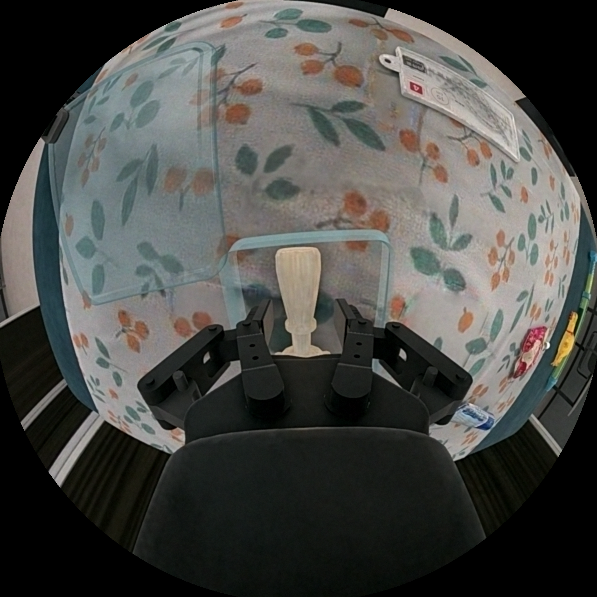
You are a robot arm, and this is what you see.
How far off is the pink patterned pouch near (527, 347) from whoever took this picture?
0.185 m
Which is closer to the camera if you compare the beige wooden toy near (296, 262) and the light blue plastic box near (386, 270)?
The beige wooden toy
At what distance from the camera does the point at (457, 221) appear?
0.146 m
